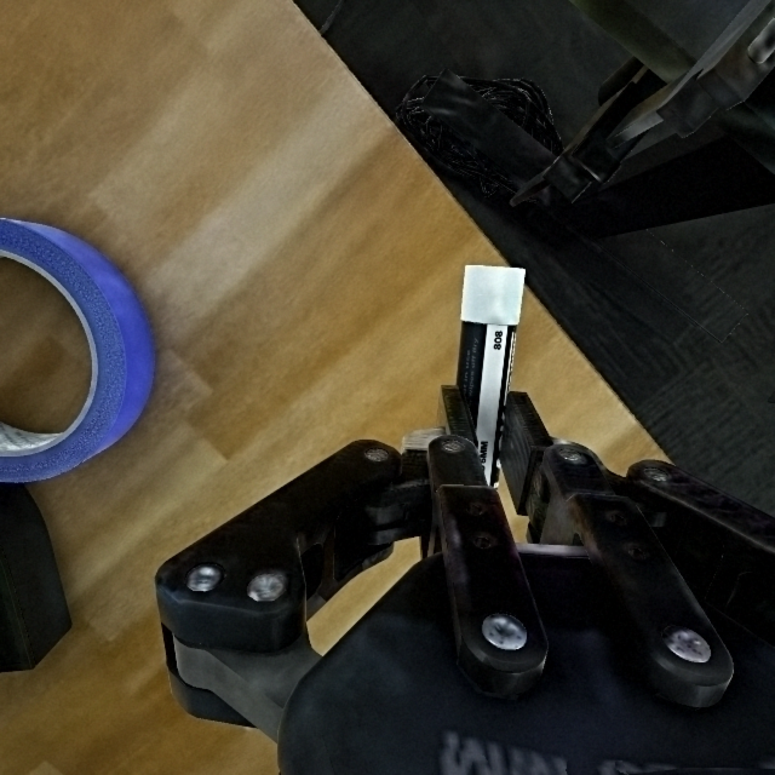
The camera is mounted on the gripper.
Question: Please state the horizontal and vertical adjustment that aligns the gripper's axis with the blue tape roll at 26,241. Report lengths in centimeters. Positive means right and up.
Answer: (-16.4, 4.9)

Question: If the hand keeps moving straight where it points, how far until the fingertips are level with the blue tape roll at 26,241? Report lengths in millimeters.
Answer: 41

